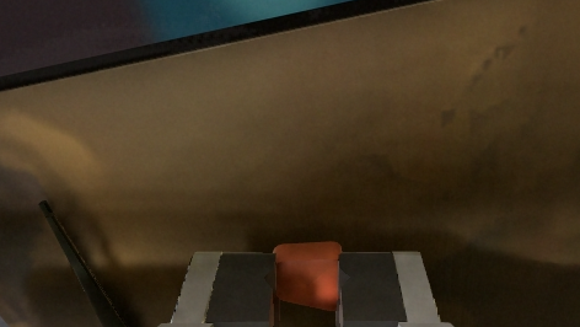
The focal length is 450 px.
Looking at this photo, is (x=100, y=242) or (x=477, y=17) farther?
(x=100, y=242)

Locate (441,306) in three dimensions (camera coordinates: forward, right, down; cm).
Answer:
(10.3, 3.6, 3.4)

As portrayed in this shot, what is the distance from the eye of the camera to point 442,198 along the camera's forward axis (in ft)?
0.287

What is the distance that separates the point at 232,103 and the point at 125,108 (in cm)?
1.9

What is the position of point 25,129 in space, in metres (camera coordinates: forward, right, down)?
(0.084, -0.047, -0.006)

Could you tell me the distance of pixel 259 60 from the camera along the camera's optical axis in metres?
0.075

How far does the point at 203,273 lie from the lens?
75 mm

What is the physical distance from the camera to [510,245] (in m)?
0.093

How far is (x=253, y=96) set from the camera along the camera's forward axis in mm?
79

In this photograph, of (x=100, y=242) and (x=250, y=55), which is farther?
(x=100, y=242)

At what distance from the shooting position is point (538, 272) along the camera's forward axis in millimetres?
97

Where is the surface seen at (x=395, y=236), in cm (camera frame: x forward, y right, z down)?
(9.3, 2.2, 1.5)

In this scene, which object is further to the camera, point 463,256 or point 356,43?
point 463,256

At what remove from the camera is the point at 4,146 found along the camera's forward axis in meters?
0.086

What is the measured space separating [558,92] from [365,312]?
49 millimetres

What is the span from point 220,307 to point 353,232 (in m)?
0.035

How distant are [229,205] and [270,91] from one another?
2.6 cm

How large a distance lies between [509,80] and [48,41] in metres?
0.070

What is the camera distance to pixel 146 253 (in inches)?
3.88

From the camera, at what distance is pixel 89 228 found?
0.313ft

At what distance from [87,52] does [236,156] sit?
3.0cm
